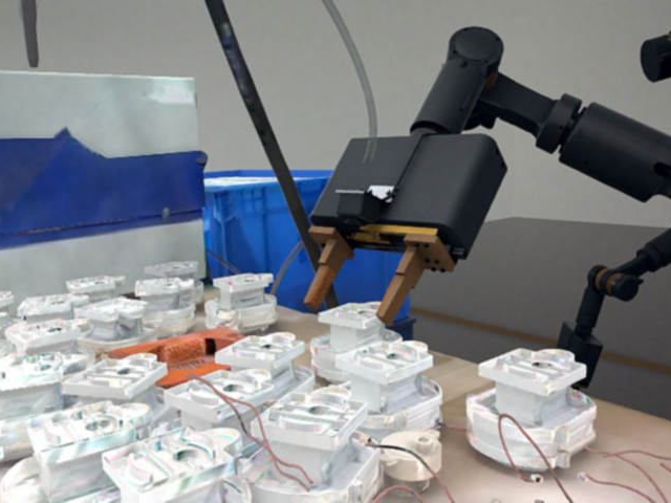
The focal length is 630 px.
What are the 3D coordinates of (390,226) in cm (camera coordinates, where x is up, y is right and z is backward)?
(1.9, 4.2, -48.5)

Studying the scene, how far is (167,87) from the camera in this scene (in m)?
0.748

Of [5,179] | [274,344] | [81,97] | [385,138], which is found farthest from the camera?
[81,97]

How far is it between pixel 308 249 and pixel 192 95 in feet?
0.924

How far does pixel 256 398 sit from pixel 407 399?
9.9cm

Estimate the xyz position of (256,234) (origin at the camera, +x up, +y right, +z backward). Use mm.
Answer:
(27, -123, -979)

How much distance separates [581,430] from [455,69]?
1.099ft

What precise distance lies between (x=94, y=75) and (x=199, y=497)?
0.561 metres

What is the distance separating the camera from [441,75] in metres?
0.564

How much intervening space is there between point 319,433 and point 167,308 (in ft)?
1.191

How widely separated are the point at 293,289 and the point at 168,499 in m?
0.791

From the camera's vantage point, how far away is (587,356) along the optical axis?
133.1 centimetres

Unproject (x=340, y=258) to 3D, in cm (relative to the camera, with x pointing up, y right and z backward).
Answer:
(-0.6, 0.4, -52.2)

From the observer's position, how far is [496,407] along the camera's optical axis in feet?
1.193

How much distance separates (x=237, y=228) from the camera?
956 mm

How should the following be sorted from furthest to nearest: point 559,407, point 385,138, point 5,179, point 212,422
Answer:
1. point 5,179
2. point 385,138
3. point 559,407
4. point 212,422

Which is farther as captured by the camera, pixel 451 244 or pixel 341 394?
pixel 451 244

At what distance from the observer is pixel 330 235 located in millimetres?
514

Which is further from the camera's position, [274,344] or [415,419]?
[274,344]

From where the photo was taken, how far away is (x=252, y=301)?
0.623 meters

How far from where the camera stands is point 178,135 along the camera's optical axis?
2.513ft

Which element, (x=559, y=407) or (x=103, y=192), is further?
(x=103, y=192)

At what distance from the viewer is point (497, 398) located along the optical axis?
363 millimetres
